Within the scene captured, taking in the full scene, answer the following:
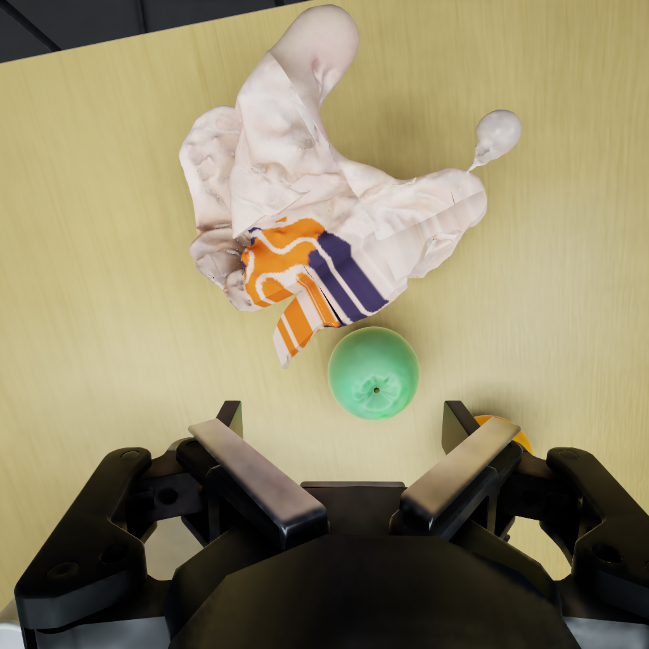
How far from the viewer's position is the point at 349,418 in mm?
436

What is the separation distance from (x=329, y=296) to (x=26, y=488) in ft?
1.258

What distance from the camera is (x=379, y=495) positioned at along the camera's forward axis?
0.397ft

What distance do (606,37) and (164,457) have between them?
1.449ft

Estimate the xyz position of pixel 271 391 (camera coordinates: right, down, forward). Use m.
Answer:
(-0.051, 0.065, 0.429)

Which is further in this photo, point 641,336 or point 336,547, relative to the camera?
point 641,336

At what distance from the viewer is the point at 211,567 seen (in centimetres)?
9.6

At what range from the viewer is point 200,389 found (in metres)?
0.428

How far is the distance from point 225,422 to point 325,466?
30.5 cm

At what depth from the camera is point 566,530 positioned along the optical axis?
13.7 cm

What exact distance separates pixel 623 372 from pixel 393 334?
0.774 feet

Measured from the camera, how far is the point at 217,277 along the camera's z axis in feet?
0.968

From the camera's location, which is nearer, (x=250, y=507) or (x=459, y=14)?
(x=250, y=507)

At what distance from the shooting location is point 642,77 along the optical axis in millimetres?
361

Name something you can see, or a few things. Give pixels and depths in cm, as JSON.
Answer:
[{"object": "pale pink crumpled cloth", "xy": [245, 173], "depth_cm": 27.9}, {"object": "green toy apple", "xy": [357, 376], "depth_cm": 34.8}]

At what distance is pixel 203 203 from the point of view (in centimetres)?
31.3

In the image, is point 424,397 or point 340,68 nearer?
point 340,68

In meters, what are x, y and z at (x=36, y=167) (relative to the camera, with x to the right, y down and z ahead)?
(-0.246, -0.134, 0.379)
